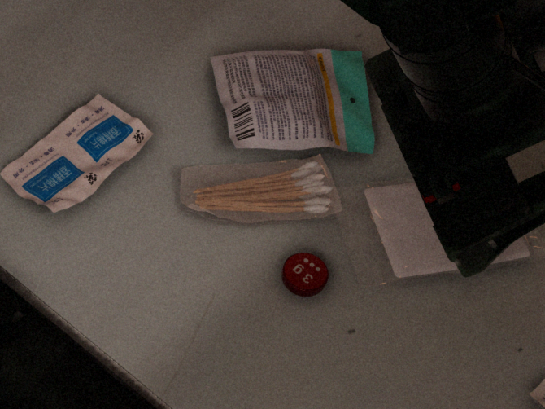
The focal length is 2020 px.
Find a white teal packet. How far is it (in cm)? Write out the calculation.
Pixel: (315, 85)
Edge pixels: (220, 101), (369, 101)
Apparent size = 369 − 220 = 149 px
Real size ≈ 9.5 cm
Distance from the camera = focal length × real size / apparent size = 2020 × 9.5 / 149 = 128.8 cm
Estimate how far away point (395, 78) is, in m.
1.138
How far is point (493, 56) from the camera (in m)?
1.036
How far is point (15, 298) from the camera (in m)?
1.157
